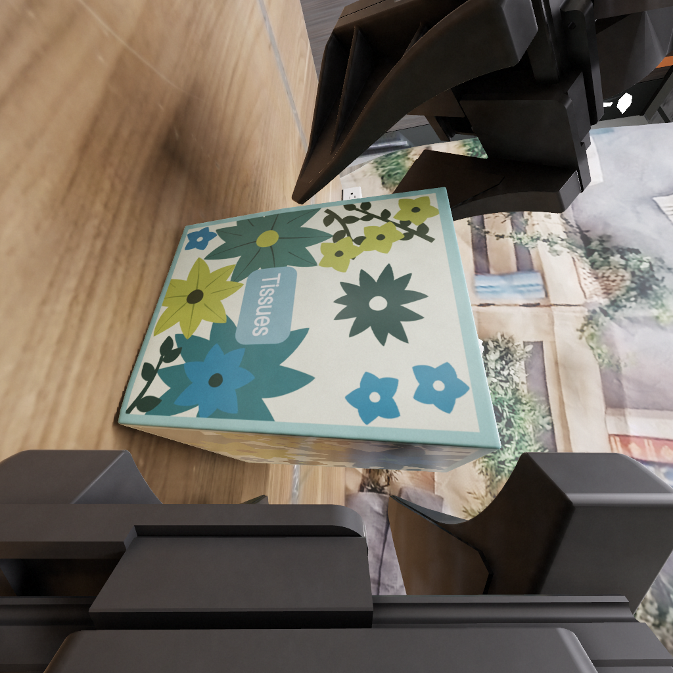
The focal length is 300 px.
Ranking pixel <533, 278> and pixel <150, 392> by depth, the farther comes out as pixel <533, 278>.
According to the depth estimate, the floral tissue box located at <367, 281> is 116 millimeters from the camera.
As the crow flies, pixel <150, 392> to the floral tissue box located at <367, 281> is 93 millimeters.
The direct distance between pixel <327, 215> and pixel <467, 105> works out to 86 millimeters.
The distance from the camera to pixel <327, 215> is 138 millimeters.
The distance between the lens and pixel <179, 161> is 156 millimeters.
